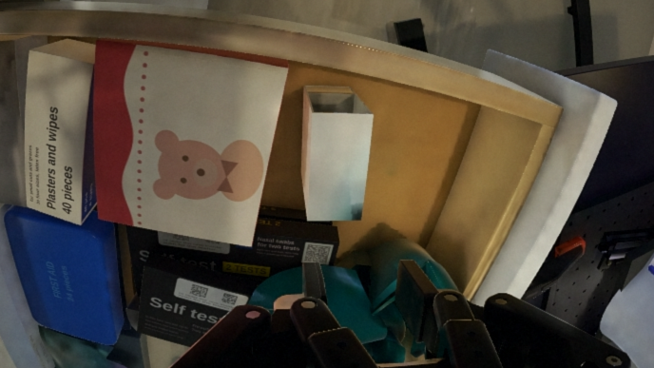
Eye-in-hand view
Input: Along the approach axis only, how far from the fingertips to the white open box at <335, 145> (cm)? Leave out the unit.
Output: 6.9
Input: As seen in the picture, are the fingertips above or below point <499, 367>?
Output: above
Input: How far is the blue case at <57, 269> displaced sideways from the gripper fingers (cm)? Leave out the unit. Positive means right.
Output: -24.2
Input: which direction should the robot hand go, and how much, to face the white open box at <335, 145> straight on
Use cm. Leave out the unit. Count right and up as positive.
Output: (-0.3, +5.4)
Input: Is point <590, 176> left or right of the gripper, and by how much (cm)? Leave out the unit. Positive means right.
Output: +28.4
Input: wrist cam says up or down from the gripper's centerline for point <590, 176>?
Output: up
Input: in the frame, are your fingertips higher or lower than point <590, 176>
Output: lower
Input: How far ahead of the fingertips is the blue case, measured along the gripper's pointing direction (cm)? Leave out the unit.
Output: 11.8
